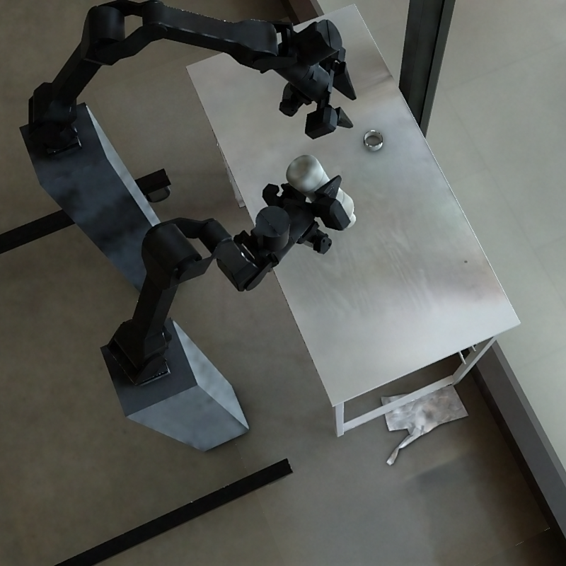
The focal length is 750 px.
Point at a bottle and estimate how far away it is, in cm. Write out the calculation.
Pixel: (304, 170)
Endpoints: (291, 162), (321, 186)
Span in the image = sqrt((321 - 291)^2 + (186 - 162)^2) = 38 px
True span: about 6.9 cm
Depth = focal length * true span / span in the image = 750 * 6.9 / 38 = 136.2 cm
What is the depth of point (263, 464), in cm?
209.6
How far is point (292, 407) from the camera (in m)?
2.143
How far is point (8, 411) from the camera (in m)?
2.142
